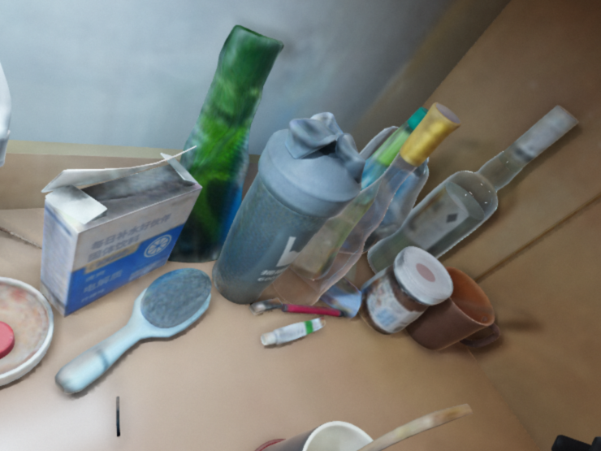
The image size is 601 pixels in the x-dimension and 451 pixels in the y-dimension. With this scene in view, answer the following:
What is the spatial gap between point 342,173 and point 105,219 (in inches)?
7.74

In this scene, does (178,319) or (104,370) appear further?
(178,319)

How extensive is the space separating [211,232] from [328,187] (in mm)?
196

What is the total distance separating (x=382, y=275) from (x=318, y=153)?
254 mm

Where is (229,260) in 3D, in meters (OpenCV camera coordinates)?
(-0.080, 0.040, 0.396)

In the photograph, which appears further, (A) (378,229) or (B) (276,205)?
(A) (378,229)

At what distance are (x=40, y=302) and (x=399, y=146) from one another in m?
0.411

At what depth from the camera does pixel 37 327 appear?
0.292 meters

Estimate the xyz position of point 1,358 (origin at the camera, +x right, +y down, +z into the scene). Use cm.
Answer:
(-24.2, 10.8, 26.2)

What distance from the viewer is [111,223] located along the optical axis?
0.268 m

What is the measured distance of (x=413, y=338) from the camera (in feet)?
1.827

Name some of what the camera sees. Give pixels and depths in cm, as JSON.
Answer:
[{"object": "large clear glass bottle", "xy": [477, 195], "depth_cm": 51.1}, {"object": "brown spread jar", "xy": [404, 284], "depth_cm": 47.1}, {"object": "grey shaker bottle", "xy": [304, 197], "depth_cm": 31.1}, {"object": "light blue hairbrush", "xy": [189, 294], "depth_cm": 36.4}]

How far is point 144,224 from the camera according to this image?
0.309 metres

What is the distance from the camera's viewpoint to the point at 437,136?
33.9 centimetres

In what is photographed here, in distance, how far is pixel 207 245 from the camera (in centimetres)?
44.8

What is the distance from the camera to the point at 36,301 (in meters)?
0.305

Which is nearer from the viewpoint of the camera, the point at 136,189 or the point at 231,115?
the point at 136,189

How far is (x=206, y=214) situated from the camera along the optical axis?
443 mm
